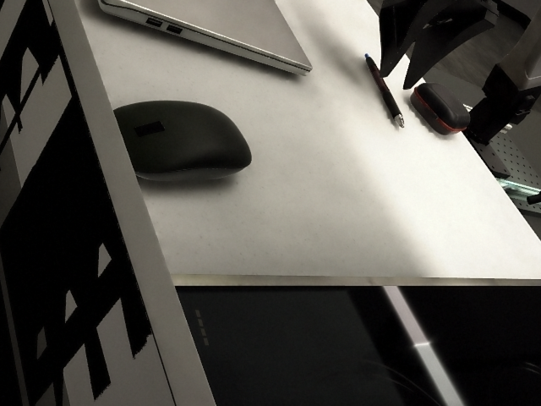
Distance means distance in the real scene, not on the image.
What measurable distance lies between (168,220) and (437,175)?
394 mm

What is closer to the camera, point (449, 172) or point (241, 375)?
point (241, 375)

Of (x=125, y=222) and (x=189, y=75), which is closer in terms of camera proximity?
(x=125, y=222)

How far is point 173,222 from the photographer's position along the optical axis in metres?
0.403

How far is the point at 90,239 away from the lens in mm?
244

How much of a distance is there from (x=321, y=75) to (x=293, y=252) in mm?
299

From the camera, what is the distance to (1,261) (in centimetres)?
31.1

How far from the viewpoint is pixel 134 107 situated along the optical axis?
1.387 feet

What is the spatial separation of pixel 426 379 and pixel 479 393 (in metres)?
0.055

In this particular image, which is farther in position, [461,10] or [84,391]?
[461,10]

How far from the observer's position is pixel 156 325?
0.685ft

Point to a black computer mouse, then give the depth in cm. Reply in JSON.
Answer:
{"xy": [178, 155], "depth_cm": 41.0}

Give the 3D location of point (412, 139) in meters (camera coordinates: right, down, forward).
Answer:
(0.163, -0.072, 0.729)

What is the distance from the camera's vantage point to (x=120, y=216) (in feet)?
0.758

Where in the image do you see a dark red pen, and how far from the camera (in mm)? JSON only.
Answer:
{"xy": [374, 69], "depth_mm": 781}

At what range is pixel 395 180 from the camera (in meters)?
0.632

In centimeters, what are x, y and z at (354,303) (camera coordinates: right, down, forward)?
(5.9, 7.0, 44.6)

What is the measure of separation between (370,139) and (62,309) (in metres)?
0.459

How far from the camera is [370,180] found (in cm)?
60.0
